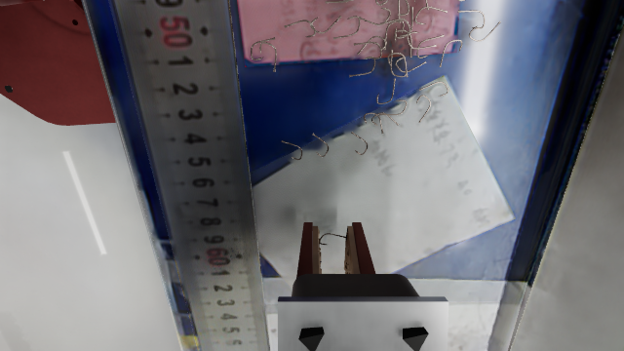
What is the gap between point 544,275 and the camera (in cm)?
17.1

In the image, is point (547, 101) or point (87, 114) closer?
point (547, 101)

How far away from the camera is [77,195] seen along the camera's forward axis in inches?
41.67

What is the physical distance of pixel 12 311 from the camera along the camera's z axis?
1.274 m

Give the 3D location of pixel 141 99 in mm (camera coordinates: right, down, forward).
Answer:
(-64, -28, 146)

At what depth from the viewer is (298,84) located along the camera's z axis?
14.4 centimetres

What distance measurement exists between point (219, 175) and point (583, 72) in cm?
14.5

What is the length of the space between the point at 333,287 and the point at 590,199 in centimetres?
12.8

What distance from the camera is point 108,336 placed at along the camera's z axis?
1335 millimetres

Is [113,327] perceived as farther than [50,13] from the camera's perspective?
Yes

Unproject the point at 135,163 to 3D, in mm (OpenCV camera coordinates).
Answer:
(-73, -5, 160)

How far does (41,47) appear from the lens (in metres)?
0.652

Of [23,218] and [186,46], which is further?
[23,218]

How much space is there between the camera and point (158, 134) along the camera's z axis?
0.152 metres

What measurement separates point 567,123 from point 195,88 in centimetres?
14.5

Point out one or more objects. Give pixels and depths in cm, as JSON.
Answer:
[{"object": "long steel ruler", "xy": [170, 42], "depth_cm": 13.6}]

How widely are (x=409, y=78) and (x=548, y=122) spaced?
59 millimetres

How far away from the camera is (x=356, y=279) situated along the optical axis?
7.5cm
